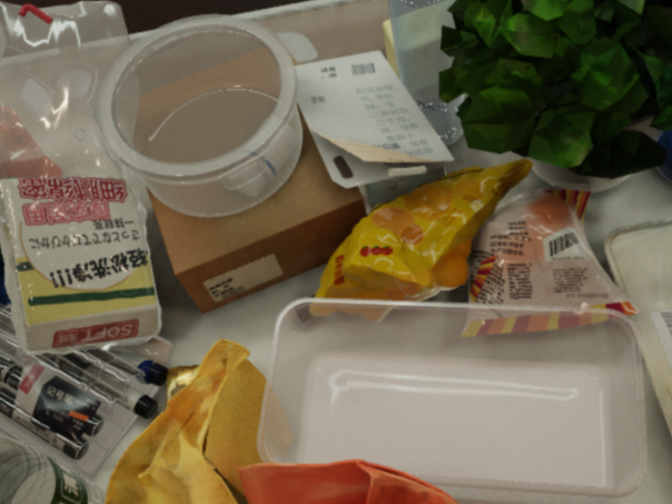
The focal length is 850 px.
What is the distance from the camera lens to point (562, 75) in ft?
1.958

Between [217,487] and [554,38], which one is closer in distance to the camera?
[554,38]

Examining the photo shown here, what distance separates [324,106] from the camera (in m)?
0.741

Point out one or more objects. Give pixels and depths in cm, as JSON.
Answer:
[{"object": "transparent plastic container", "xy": [197, 194], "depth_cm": 69.2}, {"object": "yellow snack bag", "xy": [413, 259], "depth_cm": 67.7}, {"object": "clear plastic bag", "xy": [95, 296], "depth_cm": 70.0}, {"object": "translucent rectangular tray", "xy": [507, 440], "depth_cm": 68.8}, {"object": "green potted plant", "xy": [612, 63], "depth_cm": 56.3}]

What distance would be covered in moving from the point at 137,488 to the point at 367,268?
10.07 inches

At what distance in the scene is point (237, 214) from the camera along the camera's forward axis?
0.733m

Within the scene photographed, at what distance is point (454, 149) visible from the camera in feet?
2.726

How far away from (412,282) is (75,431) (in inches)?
12.12

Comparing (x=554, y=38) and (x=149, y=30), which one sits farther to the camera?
(x=149, y=30)

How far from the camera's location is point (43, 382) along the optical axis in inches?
29.10

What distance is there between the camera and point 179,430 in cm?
64.3

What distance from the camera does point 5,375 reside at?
0.754 meters

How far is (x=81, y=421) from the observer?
0.718 m

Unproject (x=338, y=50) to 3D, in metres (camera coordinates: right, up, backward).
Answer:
(0.003, 0.215, -0.912)

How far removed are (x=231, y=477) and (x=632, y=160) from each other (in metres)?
0.384

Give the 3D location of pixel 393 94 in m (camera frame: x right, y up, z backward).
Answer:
(0.051, 0.141, -0.761)

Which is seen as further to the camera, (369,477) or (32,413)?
(32,413)

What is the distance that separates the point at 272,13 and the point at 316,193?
31.2cm
